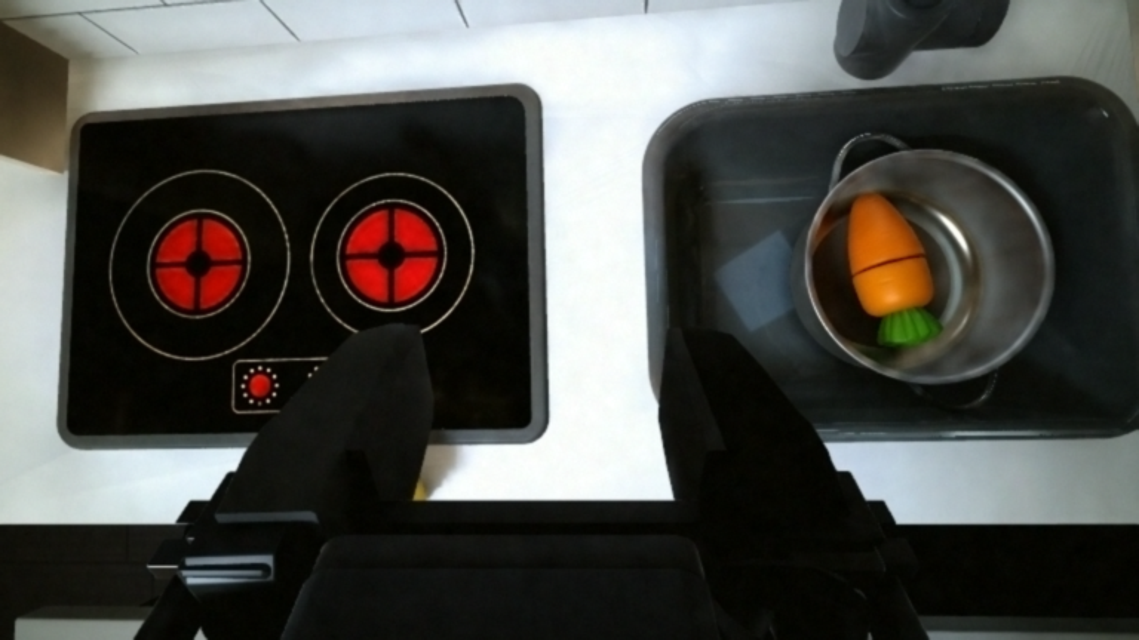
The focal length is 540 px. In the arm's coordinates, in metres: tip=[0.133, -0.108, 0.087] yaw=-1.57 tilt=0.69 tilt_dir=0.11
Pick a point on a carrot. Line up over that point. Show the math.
Carrot: at (869, 246)
Spot straight below the gripper: (588, 362)
Gap right in the picture ≈ 0.155 m
Gap up in the picture ≈ 0.065 m
Picture right, in the arm's axes = (cos(yaw), sin(yaw)) = (cos(-1.57), sin(-1.57)) = (0.001, -1.000)
Picture up, in the arm's axes = (-sin(yaw), cos(yaw)) = (1.000, 0.001)
Move = gap right * picture right + gap up * picture up = 0.155 * (0.001, -1.000) + 0.065 * (1.000, 0.001) = (0.065, -0.155) m
Goal = tip + move = (0.133, -0.108) + (0.065, -0.155) = (0.198, -0.263) m
Length of the move = sqrt(0.065^2 + (-0.155)^2) = 0.168 m
Lined up before the move (within 0.02 m)? 0.168 >= 0.02, so no
